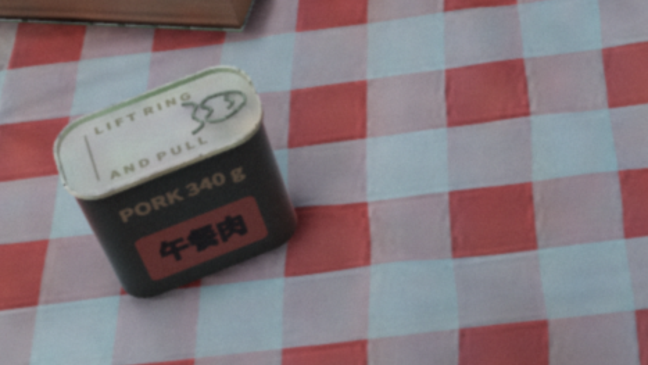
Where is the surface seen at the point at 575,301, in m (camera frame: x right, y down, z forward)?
(0.113, 0.054, 0.771)

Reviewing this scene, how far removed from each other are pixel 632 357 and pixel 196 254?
209 mm

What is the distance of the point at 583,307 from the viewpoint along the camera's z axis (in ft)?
2.520

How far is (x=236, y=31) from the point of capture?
929mm

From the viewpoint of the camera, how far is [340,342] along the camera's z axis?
2.576 ft

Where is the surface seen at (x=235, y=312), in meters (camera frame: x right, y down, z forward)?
(-0.041, 0.061, 0.809)

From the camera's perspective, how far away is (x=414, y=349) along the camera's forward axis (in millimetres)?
774

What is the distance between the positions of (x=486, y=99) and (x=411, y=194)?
0.225ft

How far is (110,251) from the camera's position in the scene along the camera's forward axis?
79.9 centimetres

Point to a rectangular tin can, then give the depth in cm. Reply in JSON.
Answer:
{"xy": [174, 208], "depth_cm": 78.4}

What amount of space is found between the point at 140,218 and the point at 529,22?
239 millimetres

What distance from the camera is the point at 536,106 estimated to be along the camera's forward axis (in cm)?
85.0

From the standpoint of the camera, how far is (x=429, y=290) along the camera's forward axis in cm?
79.3

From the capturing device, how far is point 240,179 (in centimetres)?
78.4

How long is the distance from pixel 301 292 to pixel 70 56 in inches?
8.82
